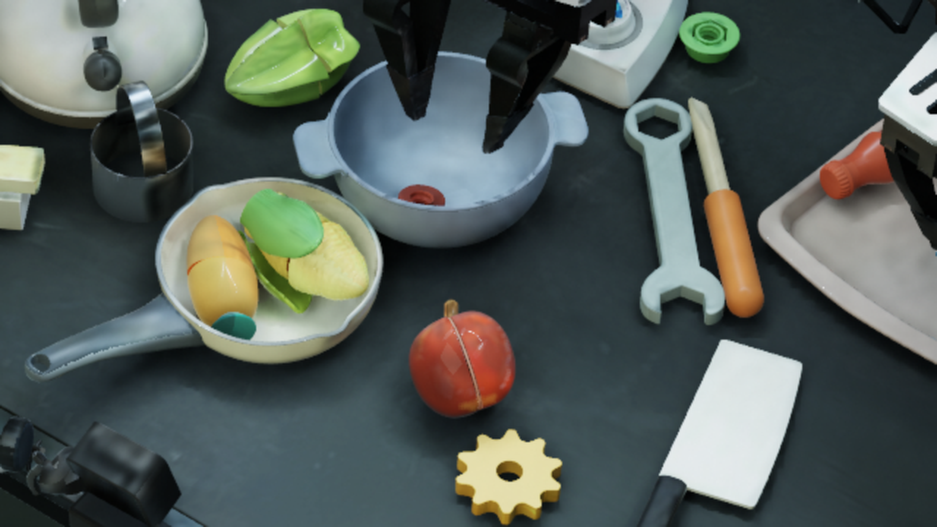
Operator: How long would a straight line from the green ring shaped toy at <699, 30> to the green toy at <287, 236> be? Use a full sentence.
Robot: The distance from the green ring shaped toy at <699, 30> to the green toy at <287, 236> is 1 foot.
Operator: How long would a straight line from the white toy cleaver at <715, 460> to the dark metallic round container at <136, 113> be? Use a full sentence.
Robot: The distance from the white toy cleaver at <715, 460> to the dark metallic round container at <136, 113> is 1 foot.
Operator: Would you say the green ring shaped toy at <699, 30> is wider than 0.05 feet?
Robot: yes
